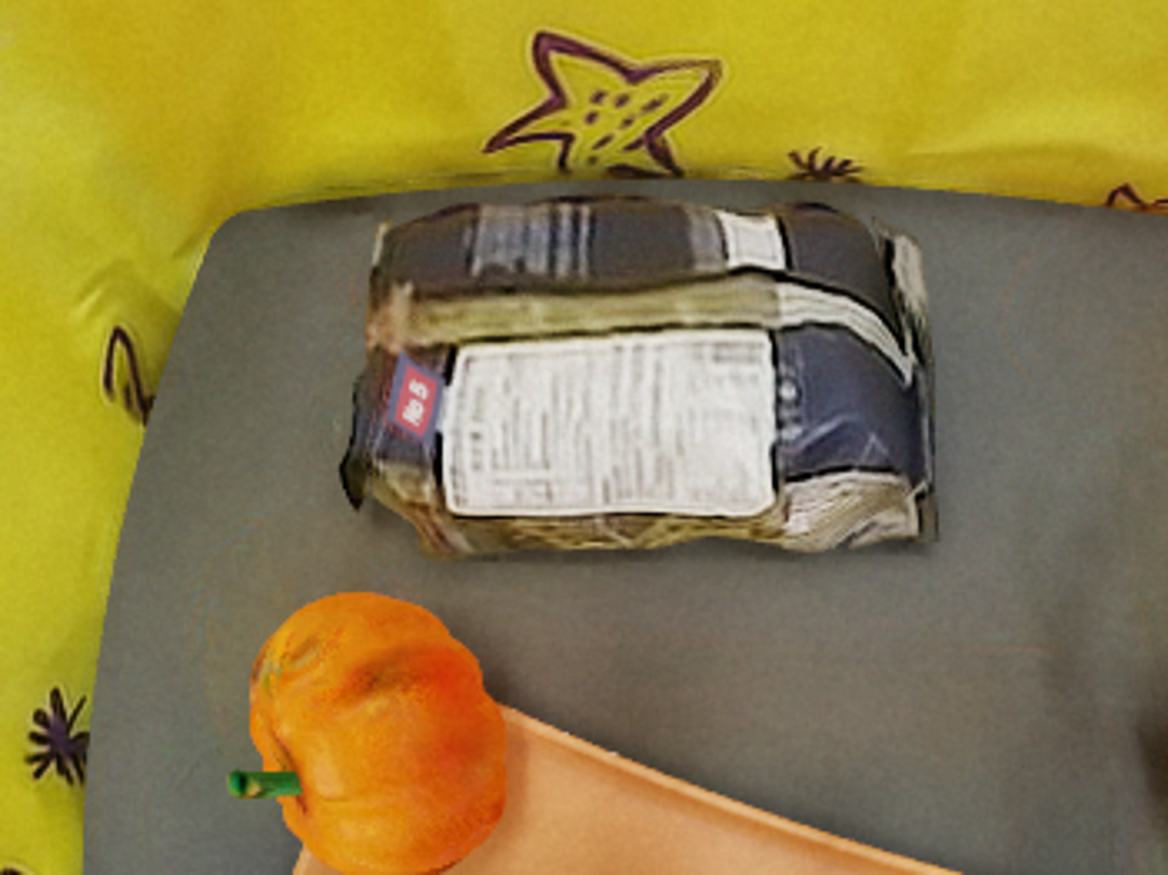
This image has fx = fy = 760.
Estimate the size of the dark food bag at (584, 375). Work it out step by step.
Actual size ≈ 20.6 cm
Edge pixels: (356, 382), (934, 366)
Size in pixels = √((934 - 356)² + (382 - 366)²) = 578 px
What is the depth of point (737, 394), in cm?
23.2
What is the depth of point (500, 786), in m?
0.189
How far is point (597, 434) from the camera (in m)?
0.227
